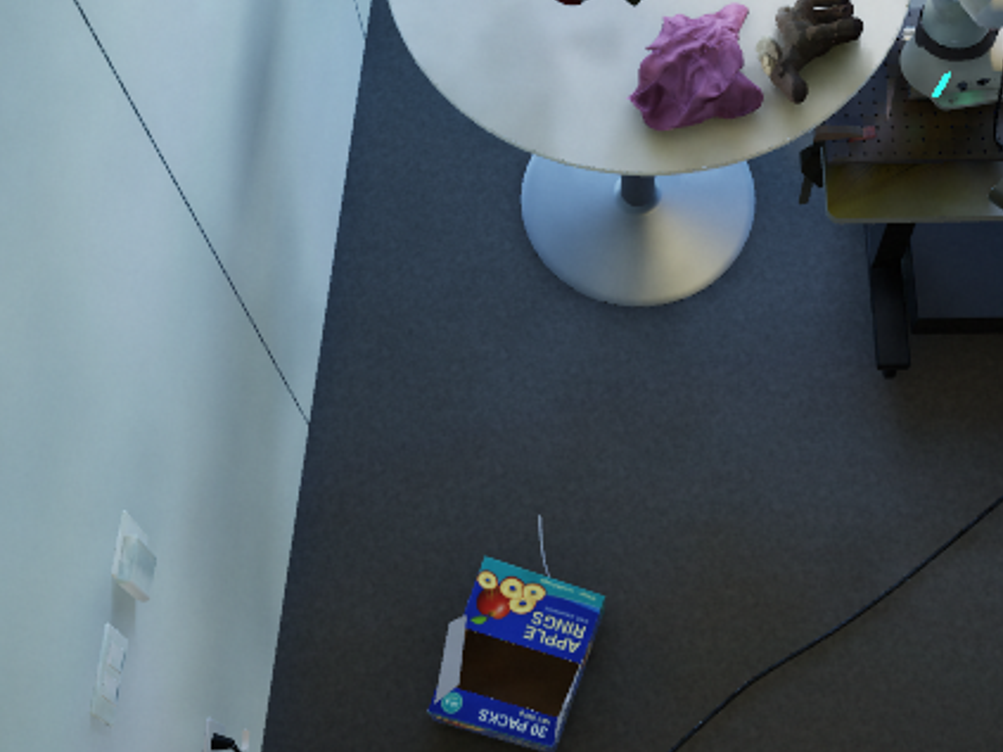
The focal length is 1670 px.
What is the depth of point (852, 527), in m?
3.518
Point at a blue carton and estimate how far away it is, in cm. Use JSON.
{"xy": [529, 620], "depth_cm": 336.1}
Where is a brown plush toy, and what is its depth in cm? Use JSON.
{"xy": [795, 27], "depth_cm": 271.6}
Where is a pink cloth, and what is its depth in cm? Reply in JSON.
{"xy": [674, 81], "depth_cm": 268.5}
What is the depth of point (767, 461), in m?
3.590
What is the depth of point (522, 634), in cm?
335.0
